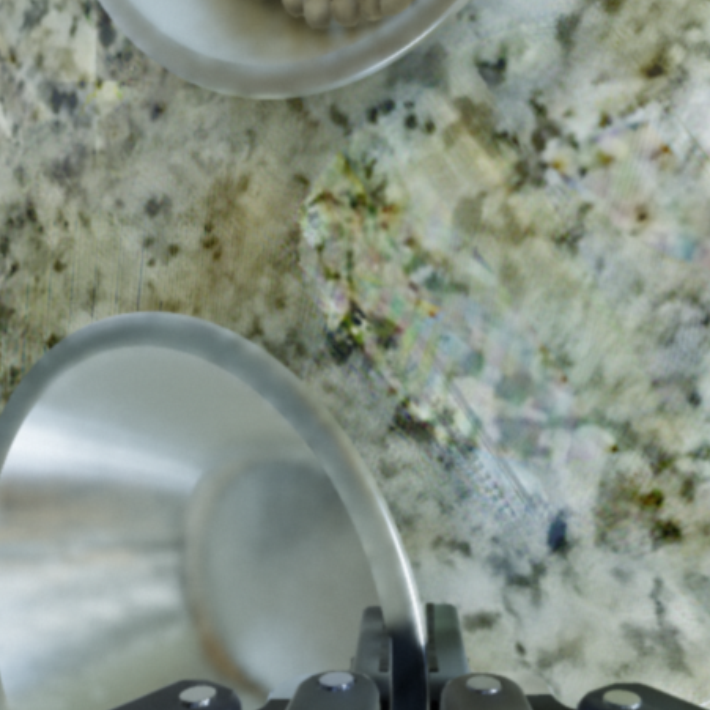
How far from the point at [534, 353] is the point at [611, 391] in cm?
about 2.4 cm
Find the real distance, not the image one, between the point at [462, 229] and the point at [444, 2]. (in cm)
about 6.7 cm
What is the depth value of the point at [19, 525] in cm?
about 20.0 cm
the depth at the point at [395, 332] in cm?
about 22.4 cm
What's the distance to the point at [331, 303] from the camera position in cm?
about 23.3 cm
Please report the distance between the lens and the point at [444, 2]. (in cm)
about 15.8 cm
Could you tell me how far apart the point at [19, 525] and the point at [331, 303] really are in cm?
about 10.8 cm
